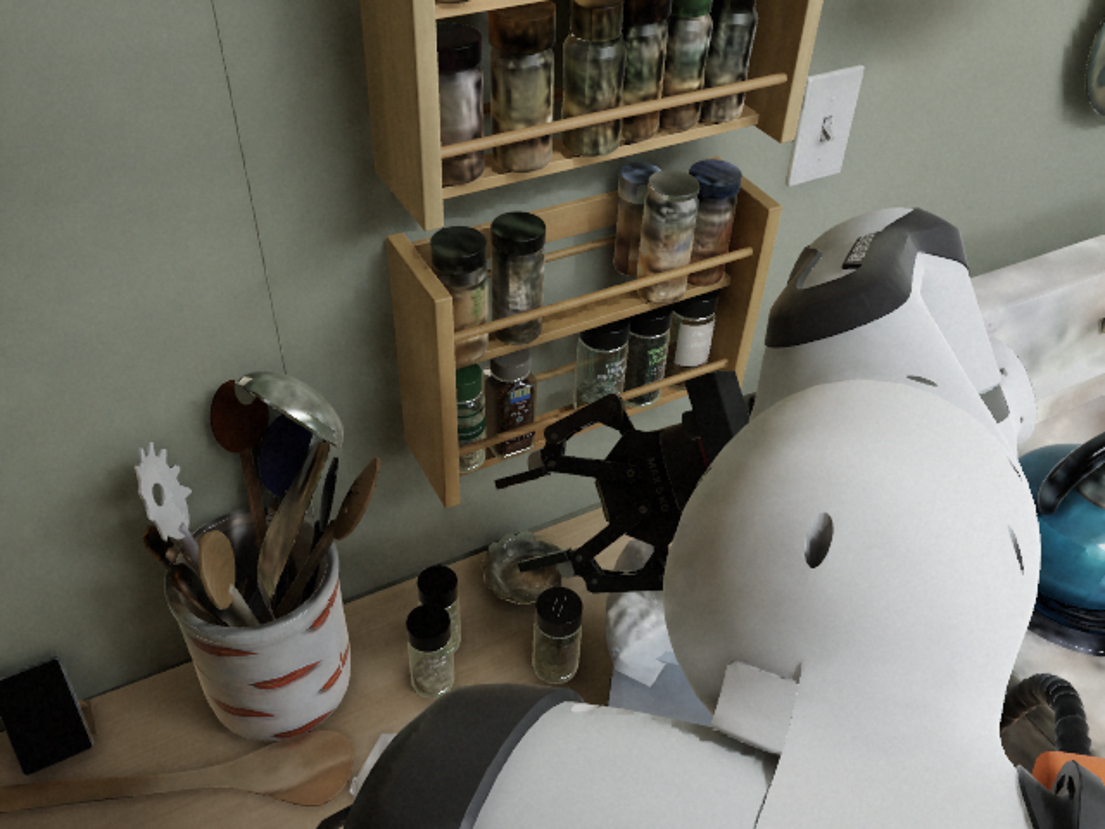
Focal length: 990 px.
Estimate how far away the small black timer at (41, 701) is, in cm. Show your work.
Actual size ≈ 9.0 cm
Edge pixels: (27, 666), (65, 759)
Size in pixels = sqrt((65 - 27)^2 + (759 - 666)^2) = 100 px
Depth = focal length * actual size / size in pixels = 990 * 9.0 / 100 = 89.1 cm
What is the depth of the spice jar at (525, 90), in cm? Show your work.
Actual size ≈ 4.5 cm
Edge pixels: (490, 90), (554, 90)
Size in pixels = 554 - 490 = 64 px
Depth = focal length * actual size / size in pixels = 990 * 4.5 / 64 = 69.6 cm
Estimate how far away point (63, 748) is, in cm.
88.4
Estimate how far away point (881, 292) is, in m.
0.391
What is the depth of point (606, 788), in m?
0.235
